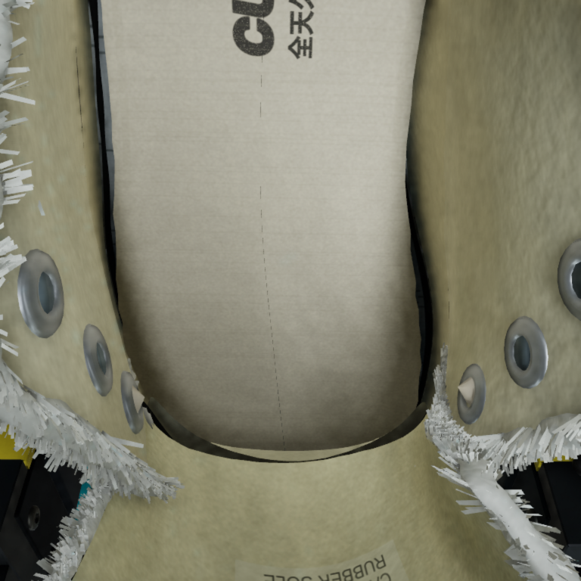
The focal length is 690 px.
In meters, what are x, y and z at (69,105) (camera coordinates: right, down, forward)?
(-0.037, -0.031, 0.116)

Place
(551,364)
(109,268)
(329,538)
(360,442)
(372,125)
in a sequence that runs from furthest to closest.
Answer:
(360,442), (109,268), (372,125), (329,538), (551,364)

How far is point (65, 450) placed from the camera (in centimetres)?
8.6

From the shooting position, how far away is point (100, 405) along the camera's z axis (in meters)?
0.100

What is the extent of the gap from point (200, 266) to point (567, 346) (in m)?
0.103

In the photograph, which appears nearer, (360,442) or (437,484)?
(437,484)

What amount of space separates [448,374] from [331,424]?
0.078 metres

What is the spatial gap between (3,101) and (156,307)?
0.345 feet

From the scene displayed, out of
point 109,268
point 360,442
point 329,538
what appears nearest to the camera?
point 329,538

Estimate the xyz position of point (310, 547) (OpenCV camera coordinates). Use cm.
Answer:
(0.3, 4.4, 11.9)

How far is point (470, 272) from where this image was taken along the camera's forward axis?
0.123 metres

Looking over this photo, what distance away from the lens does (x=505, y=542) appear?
0.254ft

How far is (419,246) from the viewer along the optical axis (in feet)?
0.578

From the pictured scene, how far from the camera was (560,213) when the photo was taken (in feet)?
0.300

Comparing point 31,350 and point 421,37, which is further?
point 421,37

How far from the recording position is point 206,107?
0.488 ft

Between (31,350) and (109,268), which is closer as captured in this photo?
(31,350)

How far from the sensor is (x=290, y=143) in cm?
15.4

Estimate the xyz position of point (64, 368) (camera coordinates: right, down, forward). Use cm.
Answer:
(-2.9, 1.0, 9.0)

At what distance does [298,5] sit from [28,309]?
0.277 feet

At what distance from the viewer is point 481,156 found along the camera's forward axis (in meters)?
0.113

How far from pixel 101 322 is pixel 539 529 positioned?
0.235ft

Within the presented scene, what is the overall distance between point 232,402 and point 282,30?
4.19 inches
